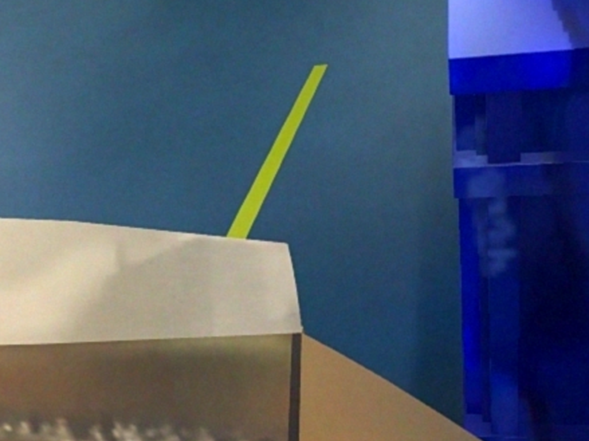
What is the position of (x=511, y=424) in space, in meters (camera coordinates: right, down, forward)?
(0.137, 0.129, 0.431)

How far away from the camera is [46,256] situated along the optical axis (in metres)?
0.348

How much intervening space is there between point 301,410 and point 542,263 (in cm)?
19.1

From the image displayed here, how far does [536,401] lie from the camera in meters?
0.431

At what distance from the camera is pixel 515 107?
0.324 meters

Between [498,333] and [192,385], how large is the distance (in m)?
0.185

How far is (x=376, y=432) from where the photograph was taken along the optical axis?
0.756 ft

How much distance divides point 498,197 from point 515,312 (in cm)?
7.6

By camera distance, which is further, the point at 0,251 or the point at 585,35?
the point at 0,251

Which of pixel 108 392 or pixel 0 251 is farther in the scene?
pixel 0 251

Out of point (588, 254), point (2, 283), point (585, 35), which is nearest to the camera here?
point (585, 35)

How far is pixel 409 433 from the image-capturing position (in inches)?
8.93

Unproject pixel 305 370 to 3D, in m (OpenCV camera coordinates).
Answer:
(0.004, 0.058, 0.266)

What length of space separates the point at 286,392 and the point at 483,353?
0.165 meters

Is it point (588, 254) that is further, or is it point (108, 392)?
point (588, 254)

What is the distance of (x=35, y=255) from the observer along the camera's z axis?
35.0cm

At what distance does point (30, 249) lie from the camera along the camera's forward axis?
35.4cm

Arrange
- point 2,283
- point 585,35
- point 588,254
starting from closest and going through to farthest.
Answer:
point 585,35 → point 2,283 → point 588,254

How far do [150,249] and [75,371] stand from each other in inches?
2.61

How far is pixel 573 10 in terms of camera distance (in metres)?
0.352

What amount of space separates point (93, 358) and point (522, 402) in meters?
0.270

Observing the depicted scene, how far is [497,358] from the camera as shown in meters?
0.406

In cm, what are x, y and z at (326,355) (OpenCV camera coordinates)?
(1.3, 5.3, 26.9)
